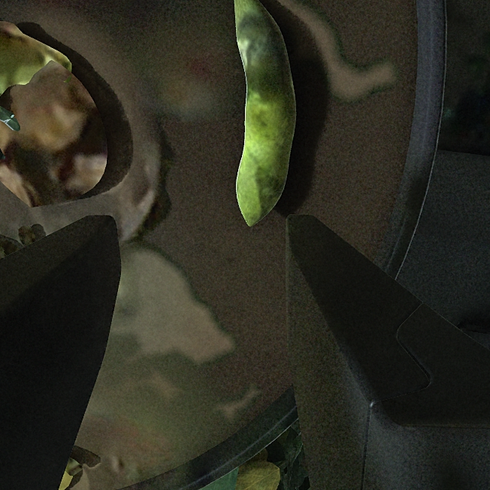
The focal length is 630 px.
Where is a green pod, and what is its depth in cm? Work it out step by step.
Location: (279, 100)
Edge pixels: (263, 6), (267, 214)
Apparent size = √((267 - 263)² + (214 - 6)²) = 208 px
Real size ≈ 4.5 cm
Depth = focal length × real size / apparent size = 630 × 4.5 / 208 = 13.6 cm
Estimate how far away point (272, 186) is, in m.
0.141
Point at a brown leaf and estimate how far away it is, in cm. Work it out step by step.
Location: (61, 115)
Edge pixels: (10, 85), (79, 195)
Apparent size = √((79 - 10)² + (195 - 85)²) = 130 px
Real size ≈ 2.9 cm
Depth = focal length × real size / apparent size = 630 × 2.9 / 130 = 14.1 cm
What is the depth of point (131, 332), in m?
0.167
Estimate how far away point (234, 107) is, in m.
0.144
